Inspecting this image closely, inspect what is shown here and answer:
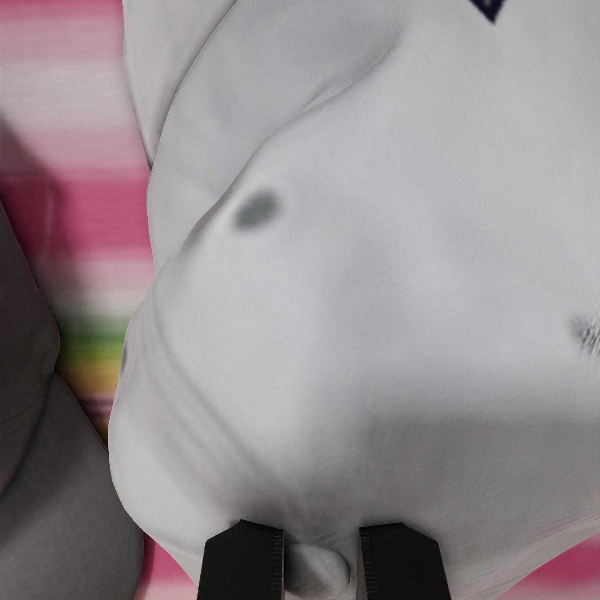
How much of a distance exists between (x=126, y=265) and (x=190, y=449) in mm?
119

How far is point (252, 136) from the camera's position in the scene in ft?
0.513

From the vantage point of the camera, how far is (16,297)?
0.209 m

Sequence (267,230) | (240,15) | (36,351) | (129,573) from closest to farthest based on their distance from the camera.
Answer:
1. (267,230)
2. (240,15)
3. (36,351)
4. (129,573)

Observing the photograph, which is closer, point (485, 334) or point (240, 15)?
point (485, 334)

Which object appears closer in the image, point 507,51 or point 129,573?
point 507,51

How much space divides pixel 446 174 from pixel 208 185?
69mm

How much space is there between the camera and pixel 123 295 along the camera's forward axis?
0.240 metres

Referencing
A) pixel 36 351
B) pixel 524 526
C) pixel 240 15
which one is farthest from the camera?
pixel 36 351

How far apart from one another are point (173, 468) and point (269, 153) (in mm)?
65

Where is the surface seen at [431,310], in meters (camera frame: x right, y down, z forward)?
(0.022, 0.002, 0.116)

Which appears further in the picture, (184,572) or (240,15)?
(184,572)

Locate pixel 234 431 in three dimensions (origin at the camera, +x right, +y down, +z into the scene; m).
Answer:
(-0.011, 0.022, 0.119)

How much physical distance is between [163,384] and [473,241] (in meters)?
0.058

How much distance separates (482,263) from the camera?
0.117 metres

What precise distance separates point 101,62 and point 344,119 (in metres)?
0.125

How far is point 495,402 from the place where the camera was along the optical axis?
124 millimetres

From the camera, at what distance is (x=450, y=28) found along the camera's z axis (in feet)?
0.378

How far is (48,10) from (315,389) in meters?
0.154

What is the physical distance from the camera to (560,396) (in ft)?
0.404

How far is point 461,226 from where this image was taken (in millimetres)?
117

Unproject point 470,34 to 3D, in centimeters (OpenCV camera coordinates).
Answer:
(2.8, -4.4, 11.6)

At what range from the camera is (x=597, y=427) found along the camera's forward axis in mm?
126
